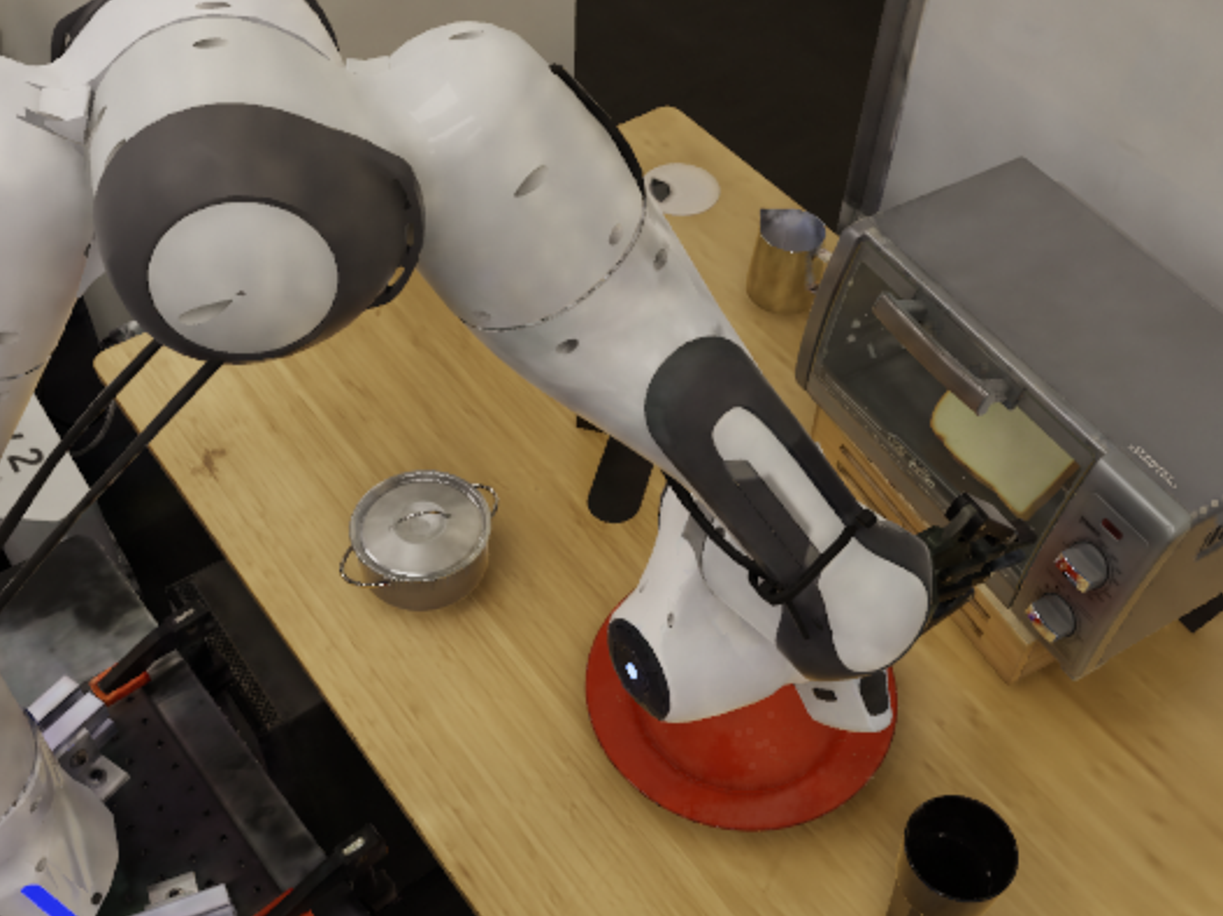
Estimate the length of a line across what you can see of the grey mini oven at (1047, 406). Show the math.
Actual size ≈ 28.8 cm
Opposite edges: (925, 520), (1185, 279)
Size in the image = √((1185 − 925)² + (520 − 279)²) = 355 px
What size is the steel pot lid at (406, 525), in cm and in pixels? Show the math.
Actual size ≈ 12.0 cm
Opposite edges: (351, 525), (490, 525)
Size in the image = 490 − 351 = 139 px
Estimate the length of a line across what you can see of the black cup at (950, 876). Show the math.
Actual size ≈ 7.5 cm
Opposite edges: (895, 863), (1004, 890)
Size in the image = √((1004 − 895)² + (890 − 863)²) = 112 px
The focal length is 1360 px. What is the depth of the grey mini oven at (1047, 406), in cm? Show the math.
Distance = focal length × actual size ÷ size in the image = 1360 × 28.8 ÷ 355 = 110.3 cm
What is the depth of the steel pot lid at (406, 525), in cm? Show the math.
Distance = focal length × actual size ÷ size in the image = 1360 × 12.0 ÷ 139 = 117.4 cm
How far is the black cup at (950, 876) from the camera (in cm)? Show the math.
Distance = focal length × actual size ÷ size in the image = 1360 × 7.5 ÷ 112 = 91.1 cm
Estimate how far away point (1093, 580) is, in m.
1.001
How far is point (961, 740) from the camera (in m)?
1.118
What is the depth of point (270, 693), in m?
1.347
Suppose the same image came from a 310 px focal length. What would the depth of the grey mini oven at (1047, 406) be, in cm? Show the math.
Distance = focal length × actual size ÷ size in the image = 310 × 28.8 ÷ 355 = 25.1 cm
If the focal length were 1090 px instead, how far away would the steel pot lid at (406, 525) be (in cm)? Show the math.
Distance = focal length × actual size ÷ size in the image = 1090 × 12.0 ÷ 139 = 94.1 cm
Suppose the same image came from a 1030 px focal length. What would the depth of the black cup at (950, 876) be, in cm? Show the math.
Distance = focal length × actual size ÷ size in the image = 1030 × 7.5 ÷ 112 = 69.0 cm
